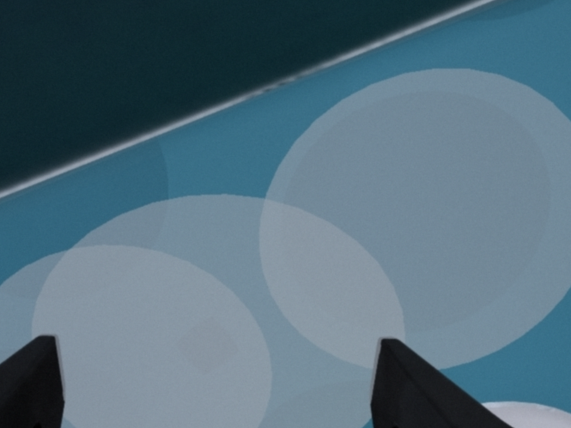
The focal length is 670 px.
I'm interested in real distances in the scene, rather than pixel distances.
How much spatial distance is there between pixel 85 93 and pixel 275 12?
0.010 m

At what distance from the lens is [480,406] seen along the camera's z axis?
8.7 cm

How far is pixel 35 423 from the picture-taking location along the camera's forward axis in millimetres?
97

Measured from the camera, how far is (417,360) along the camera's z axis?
4.05 inches

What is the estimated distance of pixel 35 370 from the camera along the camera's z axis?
96mm

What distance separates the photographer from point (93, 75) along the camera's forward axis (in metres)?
0.033

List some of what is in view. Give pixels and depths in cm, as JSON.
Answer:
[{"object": "loose clear disc", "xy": [203, 319], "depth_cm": 10.8}]

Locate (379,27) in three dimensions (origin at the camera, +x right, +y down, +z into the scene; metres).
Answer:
(0.005, -0.009, 0.034)

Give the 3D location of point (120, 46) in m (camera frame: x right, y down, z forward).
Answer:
(-0.008, -0.008, 0.032)

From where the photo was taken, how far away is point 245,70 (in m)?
0.034

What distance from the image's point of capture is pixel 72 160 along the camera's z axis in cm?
3.5

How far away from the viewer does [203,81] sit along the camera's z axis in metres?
0.033
